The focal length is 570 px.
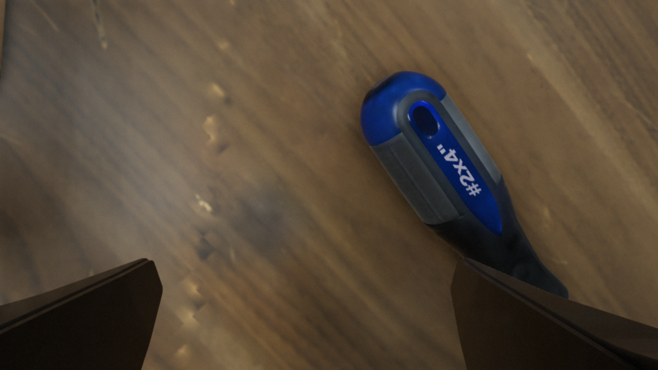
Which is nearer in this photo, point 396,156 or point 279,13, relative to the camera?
point 396,156

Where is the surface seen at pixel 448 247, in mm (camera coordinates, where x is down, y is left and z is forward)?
(26, -49, 233)

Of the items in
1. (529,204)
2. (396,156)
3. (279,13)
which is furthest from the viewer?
(529,204)

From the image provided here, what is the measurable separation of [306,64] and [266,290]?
0.089 m

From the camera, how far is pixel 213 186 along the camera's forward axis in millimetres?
216

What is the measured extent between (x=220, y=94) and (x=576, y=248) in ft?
0.530

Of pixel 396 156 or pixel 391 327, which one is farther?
pixel 391 327

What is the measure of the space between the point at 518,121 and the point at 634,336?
0.177 m

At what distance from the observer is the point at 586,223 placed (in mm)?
242

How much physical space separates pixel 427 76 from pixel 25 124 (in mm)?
145

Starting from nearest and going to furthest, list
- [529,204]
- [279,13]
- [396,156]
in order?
[396,156]
[279,13]
[529,204]

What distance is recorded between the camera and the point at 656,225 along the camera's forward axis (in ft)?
0.810

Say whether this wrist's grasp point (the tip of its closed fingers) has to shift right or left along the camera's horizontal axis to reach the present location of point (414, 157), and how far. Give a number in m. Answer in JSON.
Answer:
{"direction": "right", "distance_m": 0.034}

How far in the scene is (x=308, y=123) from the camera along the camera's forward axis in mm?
221

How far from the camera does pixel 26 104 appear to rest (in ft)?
0.670

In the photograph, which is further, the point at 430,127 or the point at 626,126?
the point at 626,126

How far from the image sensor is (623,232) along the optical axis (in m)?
0.245

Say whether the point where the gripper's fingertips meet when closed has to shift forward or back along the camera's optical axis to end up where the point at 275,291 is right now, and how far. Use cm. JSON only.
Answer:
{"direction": "forward", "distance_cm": 9.2}

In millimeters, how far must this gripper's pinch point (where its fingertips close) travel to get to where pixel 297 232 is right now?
92

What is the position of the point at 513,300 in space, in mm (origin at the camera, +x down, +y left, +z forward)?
(19, -30, 91)

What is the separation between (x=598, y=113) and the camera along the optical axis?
0.240 meters

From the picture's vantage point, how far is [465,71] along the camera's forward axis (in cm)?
23.0

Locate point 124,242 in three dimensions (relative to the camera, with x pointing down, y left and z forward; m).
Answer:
(0.022, 0.077, 0.212)

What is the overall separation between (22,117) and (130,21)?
52 mm

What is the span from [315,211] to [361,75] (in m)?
0.057

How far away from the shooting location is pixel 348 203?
0.738 feet

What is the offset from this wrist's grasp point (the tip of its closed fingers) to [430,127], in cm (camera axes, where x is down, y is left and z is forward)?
(-4.0, -4.1, 6.9)
